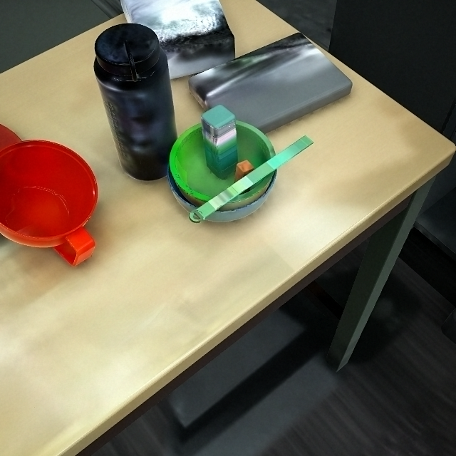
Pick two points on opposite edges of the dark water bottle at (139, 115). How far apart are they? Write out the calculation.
True size ≈ 8.7 cm
Edges: (108, 121), (174, 110)
Size in the image = √((174 - 108)² + (121 - 110)²) = 67 px
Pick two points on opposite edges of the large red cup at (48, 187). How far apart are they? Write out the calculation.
True size ≈ 14.1 cm
Edges: (48, 141), (48, 247)
Size in the image = 247 - 141 = 106 px
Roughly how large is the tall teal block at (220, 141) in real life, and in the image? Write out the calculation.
True size ≈ 10.3 cm
Edges: (216, 105), (224, 177)
Size in the image = √((224 - 216)² + (177 - 105)²) = 72 px
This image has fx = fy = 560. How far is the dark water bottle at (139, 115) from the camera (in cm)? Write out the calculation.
Depth = focal length × true size / size in the image = 560 × 8.7 / 67 = 72.7 cm
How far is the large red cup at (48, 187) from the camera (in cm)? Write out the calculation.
Depth = focal length × true size / size in the image = 560 × 14.1 / 106 = 74.5 cm
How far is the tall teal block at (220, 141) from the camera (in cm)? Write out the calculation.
Depth = focal length × true size / size in the image = 560 × 10.3 / 72 = 80.1 cm
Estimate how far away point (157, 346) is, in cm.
67.7
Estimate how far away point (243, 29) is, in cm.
99.3
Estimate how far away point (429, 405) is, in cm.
160.7
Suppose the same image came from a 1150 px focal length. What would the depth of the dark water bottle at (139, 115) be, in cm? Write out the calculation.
Depth = focal length × true size / size in the image = 1150 × 8.7 / 67 = 149.3 cm
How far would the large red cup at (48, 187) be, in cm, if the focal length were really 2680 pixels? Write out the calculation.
Depth = focal length × true size / size in the image = 2680 × 14.1 / 106 = 356.5 cm
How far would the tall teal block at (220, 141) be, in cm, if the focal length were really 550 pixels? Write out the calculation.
Depth = focal length × true size / size in the image = 550 × 10.3 / 72 = 78.7 cm
